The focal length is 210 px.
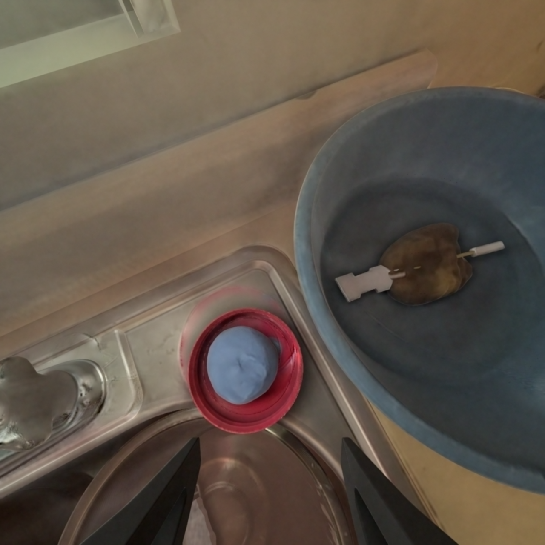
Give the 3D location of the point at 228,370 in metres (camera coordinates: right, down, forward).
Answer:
(-0.032, 0.071, 0.152)

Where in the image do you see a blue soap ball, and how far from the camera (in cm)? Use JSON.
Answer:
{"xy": [233, 355], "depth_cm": 15.4}

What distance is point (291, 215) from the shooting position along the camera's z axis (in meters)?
0.214

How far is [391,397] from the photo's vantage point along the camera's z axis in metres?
0.098

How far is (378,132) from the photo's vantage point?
15.8 centimetres

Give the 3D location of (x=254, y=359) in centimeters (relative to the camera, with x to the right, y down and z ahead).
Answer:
(-1.3, 6.4, 15.3)

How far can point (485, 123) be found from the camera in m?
0.160

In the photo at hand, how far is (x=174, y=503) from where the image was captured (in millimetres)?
67

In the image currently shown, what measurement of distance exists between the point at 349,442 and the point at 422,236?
0.171 metres

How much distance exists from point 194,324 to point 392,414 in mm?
157

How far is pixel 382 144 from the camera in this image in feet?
0.555

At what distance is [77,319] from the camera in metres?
0.189

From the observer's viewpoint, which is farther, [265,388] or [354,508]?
[265,388]

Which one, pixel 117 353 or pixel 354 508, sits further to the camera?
pixel 117 353

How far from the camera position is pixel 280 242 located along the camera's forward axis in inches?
8.12

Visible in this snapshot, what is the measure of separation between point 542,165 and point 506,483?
8.46 inches

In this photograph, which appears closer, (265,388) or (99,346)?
(265,388)

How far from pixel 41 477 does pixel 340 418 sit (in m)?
0.372
